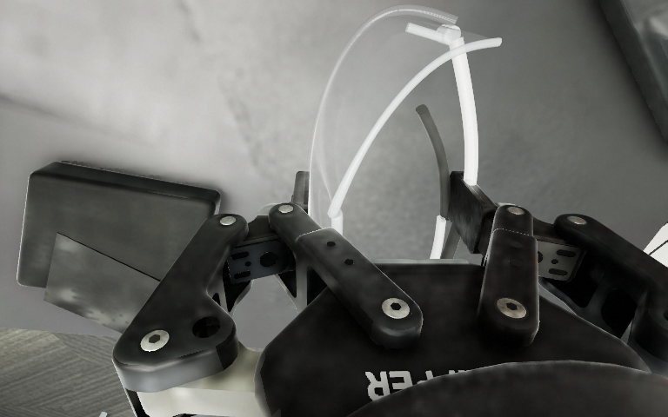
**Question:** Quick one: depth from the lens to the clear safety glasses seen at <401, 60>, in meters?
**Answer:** approximately 0.108 m

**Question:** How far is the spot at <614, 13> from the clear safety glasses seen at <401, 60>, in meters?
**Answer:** approximately 0.184 m

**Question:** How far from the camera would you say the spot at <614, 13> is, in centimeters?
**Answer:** approximately 20.4 cm

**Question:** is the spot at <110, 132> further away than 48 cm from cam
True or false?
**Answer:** false

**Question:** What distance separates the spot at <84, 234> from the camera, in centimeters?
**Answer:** approximately 24.8 cm

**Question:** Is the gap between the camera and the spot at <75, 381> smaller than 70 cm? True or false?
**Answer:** false

